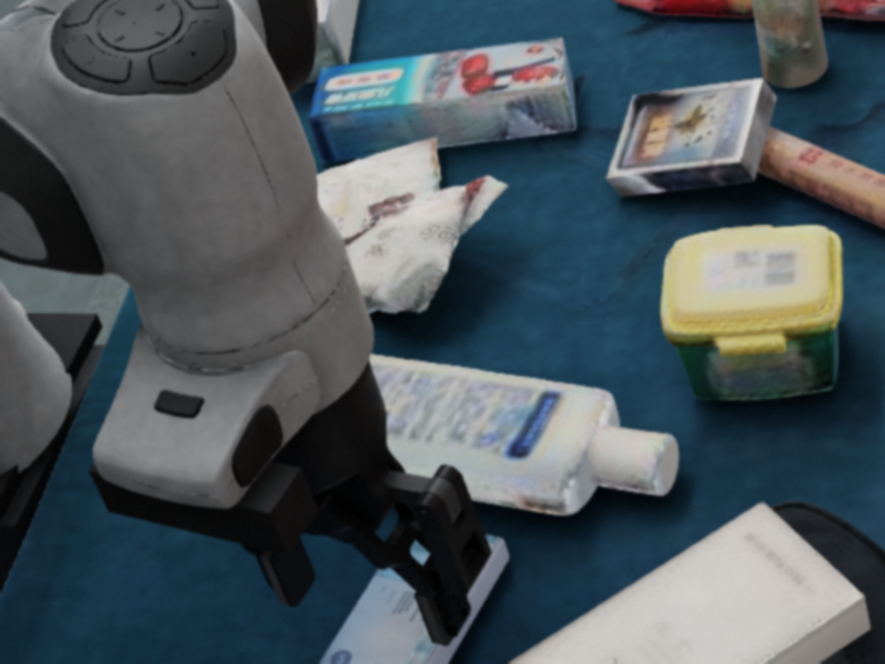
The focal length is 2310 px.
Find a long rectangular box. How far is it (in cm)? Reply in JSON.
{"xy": [382, 90], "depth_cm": 140.1}
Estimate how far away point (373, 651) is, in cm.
109.4
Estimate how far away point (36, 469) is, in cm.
126.6
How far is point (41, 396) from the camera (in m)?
1.270
